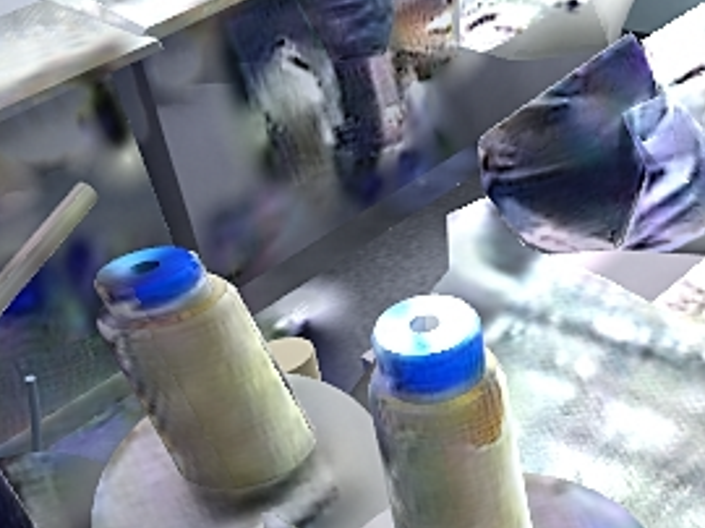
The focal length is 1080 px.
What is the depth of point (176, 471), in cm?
49.1
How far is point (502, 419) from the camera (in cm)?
33.7
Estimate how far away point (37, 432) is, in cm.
107.1
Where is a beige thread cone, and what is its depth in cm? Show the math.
Pixel: (231, 432)
Opposite edges: (135, 254), (266, 483)
Size in pixels = sqrt((266 - 135)^2 + (483 - 254)^2) = 264 px
True size: about 11.4 cm
Depth = focal length * true size / size in pixels = 1080 * 11.4 / 264 = 46.6 cm
